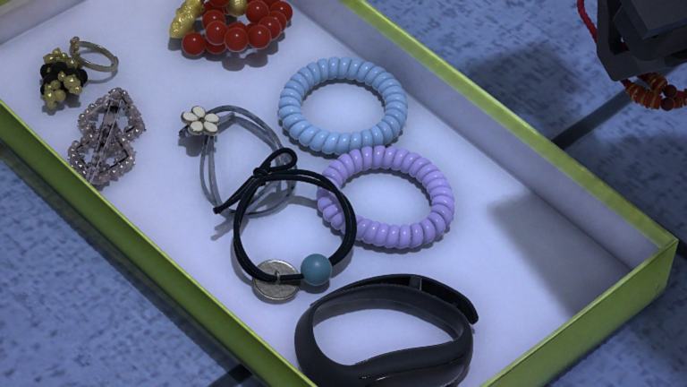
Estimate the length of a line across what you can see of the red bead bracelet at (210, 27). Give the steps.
Physical size ≈ 5.1 cm
Edges: (169, 27), (286, 27)
Apparent size = 286 - 169 = 117 px
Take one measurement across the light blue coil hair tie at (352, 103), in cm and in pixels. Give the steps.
Physical size ≈ 5.5 cm
Edges: (279, 113), (405, 97)
Apparent size = √((405 - 279)² + (113 - 97)²) = 127 px
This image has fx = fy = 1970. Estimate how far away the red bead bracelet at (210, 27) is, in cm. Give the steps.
Distance from the camera = focal length × physical size / apparent size = 1970 × 5.1 / 117 = 85.9 cm
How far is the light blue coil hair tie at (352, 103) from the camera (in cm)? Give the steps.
Distance from the camera = focal length × physical size / apparent size = 1970 × 5.5 / 127 = 85.3 cm
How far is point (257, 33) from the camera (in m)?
0.843
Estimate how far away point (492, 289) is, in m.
0.777
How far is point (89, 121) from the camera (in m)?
0.821
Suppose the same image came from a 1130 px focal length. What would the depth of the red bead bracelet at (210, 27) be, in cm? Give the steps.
Distance from the camera = focal length × physical size / apparent size = 1130 × 5.1 / 117 = 49.3 cm
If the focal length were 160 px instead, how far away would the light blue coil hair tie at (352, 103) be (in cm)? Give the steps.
Distance from the camera = focal length × physical size / apparent size = 160 × 5.5 / 127 = 6.9 cm
